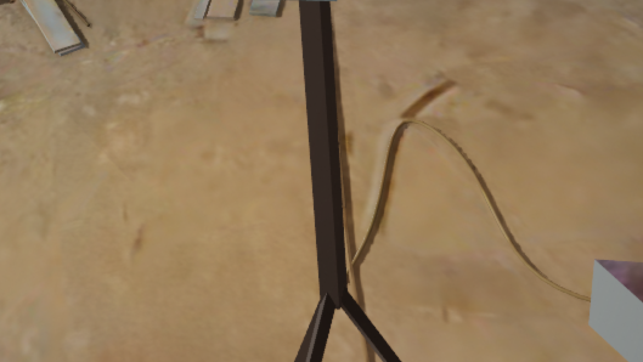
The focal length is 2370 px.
The camera is separated from point [214, 5] by 13.8 feet.
The range from the camera to point [202, 3] is 13.8 feet.
The camera is separated from point [272, 1] by 13.8 feet.
The distance between the lens and point [236, 9] is 13.8 feet.
The distance from the camera to point [61, 20] is 13.7 feet.
